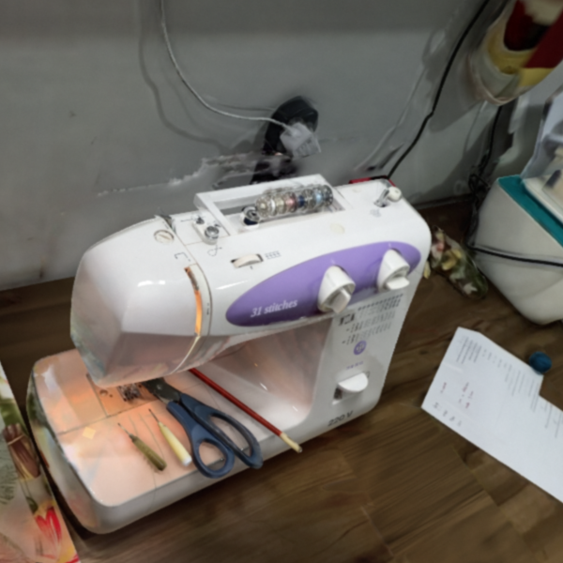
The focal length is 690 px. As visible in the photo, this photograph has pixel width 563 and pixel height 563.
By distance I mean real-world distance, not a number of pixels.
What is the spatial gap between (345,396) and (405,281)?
0.17 m

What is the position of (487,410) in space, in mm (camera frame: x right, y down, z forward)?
(282, 177, 956)

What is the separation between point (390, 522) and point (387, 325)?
0.745 ft

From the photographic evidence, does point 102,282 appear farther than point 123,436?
No

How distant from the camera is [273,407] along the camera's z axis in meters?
0.72

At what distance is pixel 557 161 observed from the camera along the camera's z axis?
118.1 cm

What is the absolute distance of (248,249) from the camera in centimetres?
57.5

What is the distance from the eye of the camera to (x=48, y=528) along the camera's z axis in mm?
636

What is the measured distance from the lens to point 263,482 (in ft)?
2.48

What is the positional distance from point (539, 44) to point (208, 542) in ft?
2.51

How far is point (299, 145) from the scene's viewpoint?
2.768 ft

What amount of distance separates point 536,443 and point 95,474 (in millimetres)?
615

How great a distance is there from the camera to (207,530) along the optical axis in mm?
694

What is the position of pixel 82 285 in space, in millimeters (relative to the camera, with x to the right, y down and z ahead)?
(-160, 3, 549)

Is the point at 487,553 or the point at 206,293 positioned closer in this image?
the point at 206,293

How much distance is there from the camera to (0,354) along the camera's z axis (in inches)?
29.38
